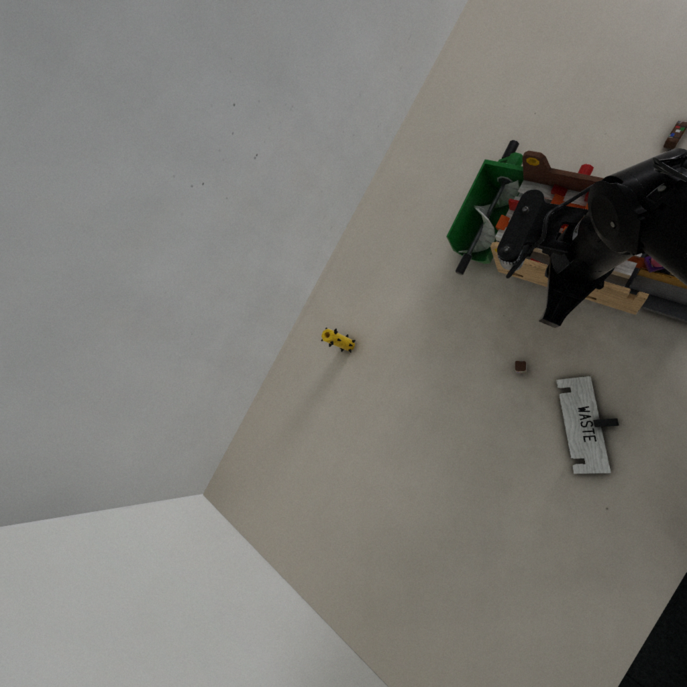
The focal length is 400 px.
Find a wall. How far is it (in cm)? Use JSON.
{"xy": [577, 412], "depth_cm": 57.1}
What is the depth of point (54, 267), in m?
0.43
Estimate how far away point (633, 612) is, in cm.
51.1
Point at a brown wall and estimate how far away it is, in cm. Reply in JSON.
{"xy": [565, 182], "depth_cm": 55.0}
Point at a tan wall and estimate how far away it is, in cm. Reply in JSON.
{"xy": [626, 299], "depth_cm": 49.3}
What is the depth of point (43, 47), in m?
0.35
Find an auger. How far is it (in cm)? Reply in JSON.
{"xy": [508, 191], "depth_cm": 62.4}
